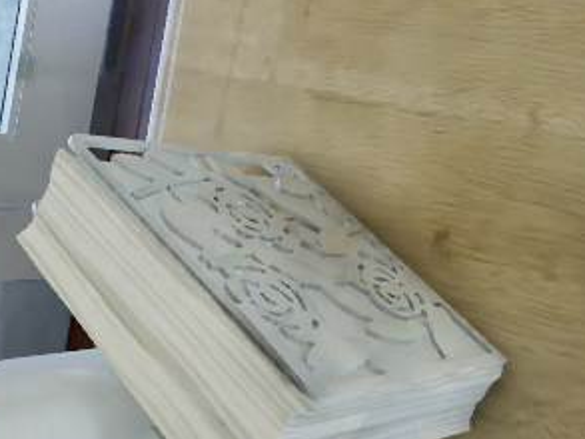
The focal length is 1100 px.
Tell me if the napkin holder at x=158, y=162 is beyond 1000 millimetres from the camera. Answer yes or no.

No.

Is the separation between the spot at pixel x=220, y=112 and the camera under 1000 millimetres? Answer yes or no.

Yes.

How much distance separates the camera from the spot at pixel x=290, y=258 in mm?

470 millimetres.

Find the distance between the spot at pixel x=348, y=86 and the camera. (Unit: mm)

560 millimetres.

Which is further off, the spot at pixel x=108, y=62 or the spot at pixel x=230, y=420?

The spot at pixel x=108, y=62.

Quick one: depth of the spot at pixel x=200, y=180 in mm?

493 millimetres.

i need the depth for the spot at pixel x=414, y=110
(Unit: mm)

537 millimetres.

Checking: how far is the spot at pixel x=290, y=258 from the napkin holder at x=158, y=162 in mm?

71 millimetres.

